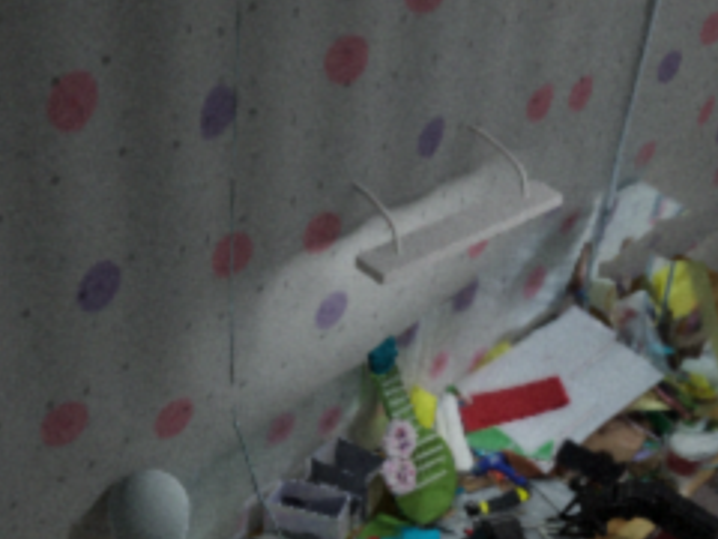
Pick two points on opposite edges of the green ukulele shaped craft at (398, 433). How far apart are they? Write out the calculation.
Physical size: about 35.7 cm
Edge pixels: (369, 374), (439, 514)
Apparent size = sqrt((439 - 369)^2 + (514 - 374)^2) = 157 px
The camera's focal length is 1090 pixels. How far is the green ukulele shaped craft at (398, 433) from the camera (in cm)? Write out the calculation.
Distance from the camera = focal length * physical size / apparent size = 1090 * 35.7 / 157 = 247.9 cm
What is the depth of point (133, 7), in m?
1.499
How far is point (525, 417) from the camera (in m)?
2.651
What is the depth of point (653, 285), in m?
2.931
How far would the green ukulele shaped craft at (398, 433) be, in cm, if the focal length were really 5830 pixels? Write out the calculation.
Distance from the camera = focal length * physical size / apparent size = 5830 * 35.7 / 157 = 1325.7 cm
